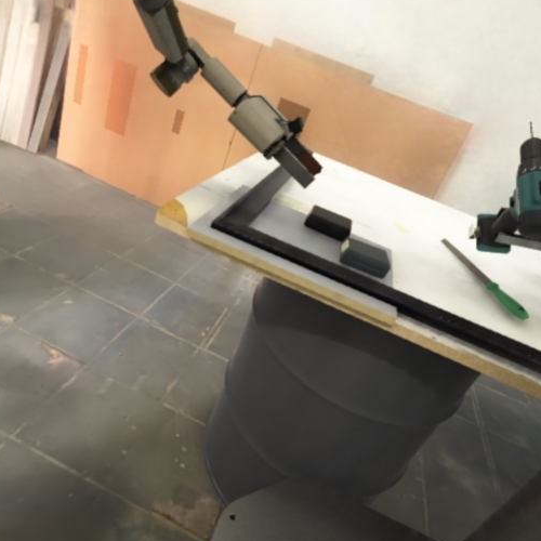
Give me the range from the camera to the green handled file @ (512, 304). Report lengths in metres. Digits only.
0.718
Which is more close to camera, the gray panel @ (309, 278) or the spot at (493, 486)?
gray panel @ (309, 278)
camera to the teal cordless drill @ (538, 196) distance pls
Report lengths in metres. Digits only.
0.597
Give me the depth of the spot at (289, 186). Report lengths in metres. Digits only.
0.942
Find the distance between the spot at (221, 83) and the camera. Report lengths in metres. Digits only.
0.675
